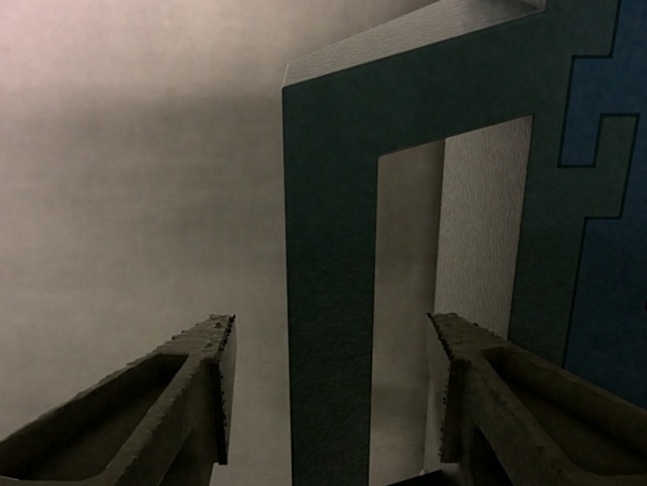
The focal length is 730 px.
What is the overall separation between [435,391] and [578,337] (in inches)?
1.12

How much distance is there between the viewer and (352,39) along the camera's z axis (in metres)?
0.13

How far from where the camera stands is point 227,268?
8.21 inches

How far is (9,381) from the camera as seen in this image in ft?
0.74

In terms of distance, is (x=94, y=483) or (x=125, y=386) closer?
(x=94, y=483)

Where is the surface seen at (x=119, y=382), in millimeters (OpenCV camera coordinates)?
(-27, 18, 95)

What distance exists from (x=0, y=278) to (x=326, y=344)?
126 millimetres

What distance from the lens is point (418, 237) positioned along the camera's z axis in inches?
8.06

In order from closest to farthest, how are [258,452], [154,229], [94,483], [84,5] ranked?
[94,483], [84,5], [154,229], [258,452]

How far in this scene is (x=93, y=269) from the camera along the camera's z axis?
209 mm

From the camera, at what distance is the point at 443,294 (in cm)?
19.2

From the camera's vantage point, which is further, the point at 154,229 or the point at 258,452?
the point at 258,452

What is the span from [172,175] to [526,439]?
140mm

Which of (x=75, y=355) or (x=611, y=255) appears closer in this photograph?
(x=611, y=255)

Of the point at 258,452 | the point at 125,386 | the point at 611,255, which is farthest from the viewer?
the point at 258,452

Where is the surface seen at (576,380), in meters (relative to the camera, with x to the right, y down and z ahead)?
(0.032, 0.017, 0.093)

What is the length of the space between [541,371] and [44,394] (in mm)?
175

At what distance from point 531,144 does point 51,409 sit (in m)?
0.08

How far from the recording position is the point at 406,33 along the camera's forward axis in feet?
0.39

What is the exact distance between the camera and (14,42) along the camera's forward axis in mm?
183

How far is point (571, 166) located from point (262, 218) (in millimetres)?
106

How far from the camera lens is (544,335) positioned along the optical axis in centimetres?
12.4

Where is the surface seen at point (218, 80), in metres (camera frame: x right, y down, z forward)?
(-0.027, -0.042, 0.187)
